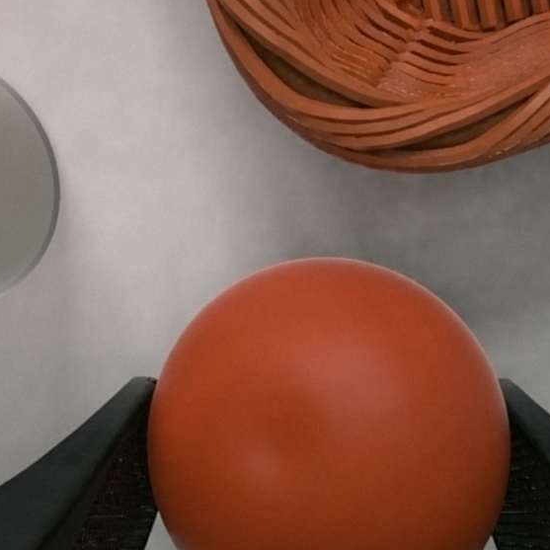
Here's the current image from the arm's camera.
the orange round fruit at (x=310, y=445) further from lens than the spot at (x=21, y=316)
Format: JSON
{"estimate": false}
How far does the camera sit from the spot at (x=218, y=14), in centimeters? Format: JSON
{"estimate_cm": 8.5}
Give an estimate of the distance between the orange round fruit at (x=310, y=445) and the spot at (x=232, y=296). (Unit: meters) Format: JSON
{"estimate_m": 0.030}
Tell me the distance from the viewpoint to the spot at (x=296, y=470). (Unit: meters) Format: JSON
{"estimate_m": 0.088}
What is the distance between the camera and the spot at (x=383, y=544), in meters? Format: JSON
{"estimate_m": 0.085}
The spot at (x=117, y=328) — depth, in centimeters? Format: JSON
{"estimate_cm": 16.6}
